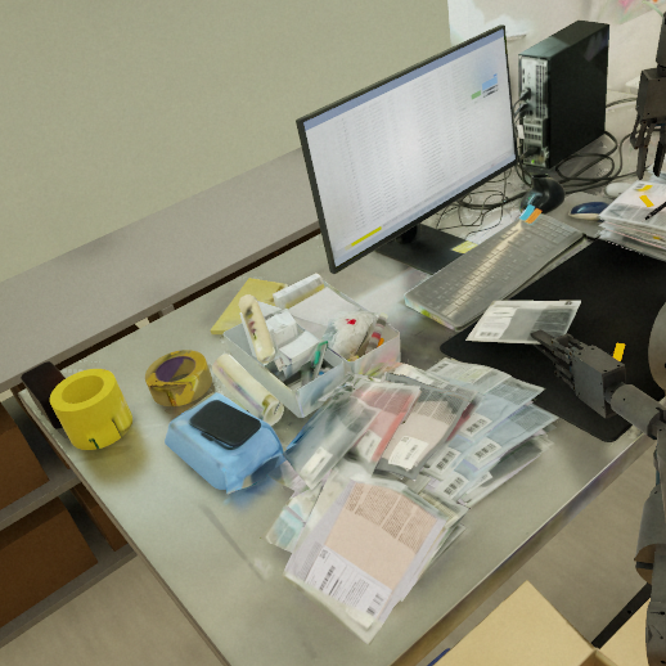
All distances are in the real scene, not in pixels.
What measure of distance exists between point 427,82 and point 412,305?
1.503 feet

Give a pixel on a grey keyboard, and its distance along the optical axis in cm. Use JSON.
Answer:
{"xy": [539, 247], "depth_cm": 161.3}

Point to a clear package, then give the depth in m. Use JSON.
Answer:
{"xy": [412, 451], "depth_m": 1.108}

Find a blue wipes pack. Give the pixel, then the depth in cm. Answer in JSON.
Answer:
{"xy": [251, 444], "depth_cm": 121.0}

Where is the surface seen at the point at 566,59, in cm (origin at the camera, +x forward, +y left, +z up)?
(182.7, -58.4, 68.3)

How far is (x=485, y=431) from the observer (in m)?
1.14

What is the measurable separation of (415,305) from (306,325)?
0.23 meters

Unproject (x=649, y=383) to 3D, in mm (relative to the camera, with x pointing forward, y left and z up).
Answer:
(1232, -543, -87)

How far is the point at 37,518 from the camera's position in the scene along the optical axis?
199.6cm

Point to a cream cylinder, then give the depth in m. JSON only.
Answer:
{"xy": [259, 400], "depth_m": 1.296}

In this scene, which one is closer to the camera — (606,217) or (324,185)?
(324,185)

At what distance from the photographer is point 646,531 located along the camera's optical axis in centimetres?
83.3

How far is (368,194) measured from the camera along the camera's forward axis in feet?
4.93

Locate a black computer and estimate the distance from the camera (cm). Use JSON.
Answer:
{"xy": [571, 54], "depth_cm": 183.6}

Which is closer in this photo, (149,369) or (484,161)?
(149,369)

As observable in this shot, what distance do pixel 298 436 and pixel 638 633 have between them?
23.06 inches

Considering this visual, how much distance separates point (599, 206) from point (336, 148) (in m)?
0.68

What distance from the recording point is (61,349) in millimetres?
1791

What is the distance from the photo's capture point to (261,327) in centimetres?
136.3

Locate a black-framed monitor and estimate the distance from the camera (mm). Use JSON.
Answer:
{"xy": [433, 117], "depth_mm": 1556}

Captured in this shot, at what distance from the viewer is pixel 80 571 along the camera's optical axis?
2.11 meters

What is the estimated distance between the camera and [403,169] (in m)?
1.54

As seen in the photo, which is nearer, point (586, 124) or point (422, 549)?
point (422, 549)
